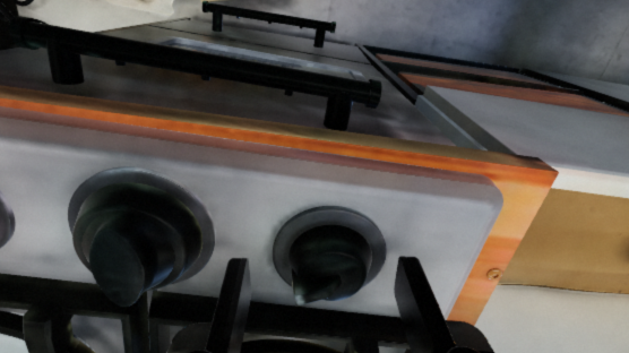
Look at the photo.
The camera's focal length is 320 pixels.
TCP aim correction toward the point at [505, 321] - right 157 millimetres, down 139 millimetres
the point at [418, 182] depth - 128 millimetres
jaw tip to the point at [618, 257] distance - 309 millimetres
the point at [418, 182] left/right of gripper - right
fingers to the point at [505, 321] forward along the gripper's axis - 74 millimetres
